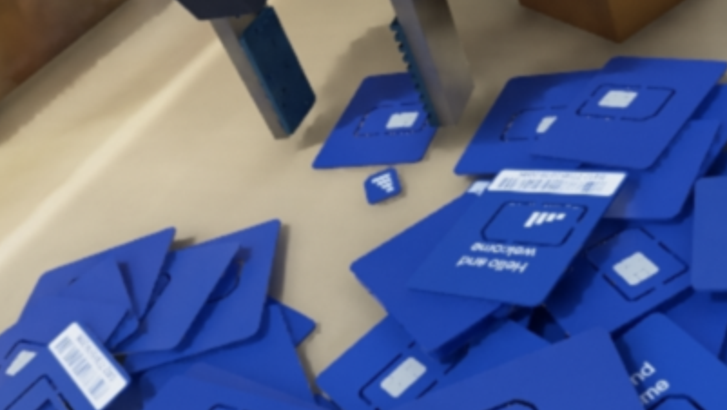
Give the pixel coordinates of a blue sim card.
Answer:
(388, 107)

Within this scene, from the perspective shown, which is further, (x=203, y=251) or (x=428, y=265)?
(x=203, y=251)

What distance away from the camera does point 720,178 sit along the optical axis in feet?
0.804

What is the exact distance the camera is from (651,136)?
0.891ft

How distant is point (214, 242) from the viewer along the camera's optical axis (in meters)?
0.325

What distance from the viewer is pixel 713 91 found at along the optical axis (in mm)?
282

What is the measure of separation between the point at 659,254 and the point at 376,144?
125 millimetres

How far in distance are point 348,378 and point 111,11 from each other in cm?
34.4

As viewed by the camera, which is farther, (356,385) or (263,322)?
(263,322)

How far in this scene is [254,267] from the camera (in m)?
0.303

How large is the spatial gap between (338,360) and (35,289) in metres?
0.136

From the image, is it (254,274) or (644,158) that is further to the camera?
(254,274)

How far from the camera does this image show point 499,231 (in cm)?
26.1

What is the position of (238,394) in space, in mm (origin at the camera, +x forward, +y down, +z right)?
(258, 49, -32)

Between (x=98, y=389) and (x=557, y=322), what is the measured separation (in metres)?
0.129

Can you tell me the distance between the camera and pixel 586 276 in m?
0.243

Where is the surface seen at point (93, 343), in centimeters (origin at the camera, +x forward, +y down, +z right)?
(29.3, 4.0, -7.8)

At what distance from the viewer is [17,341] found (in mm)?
315
